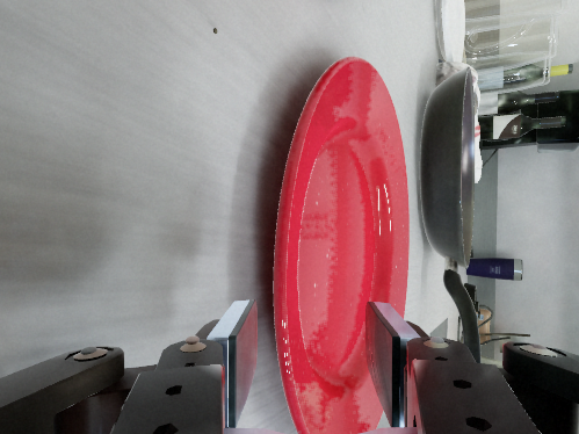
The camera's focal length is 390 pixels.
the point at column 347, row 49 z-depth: 28.5 cm
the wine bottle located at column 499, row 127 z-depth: 114.7 cm
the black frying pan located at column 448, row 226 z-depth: 51.1 cm
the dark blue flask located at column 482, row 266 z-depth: 136.7 cm
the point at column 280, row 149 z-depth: 20.0 cm
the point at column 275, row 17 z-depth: 19.5 cm
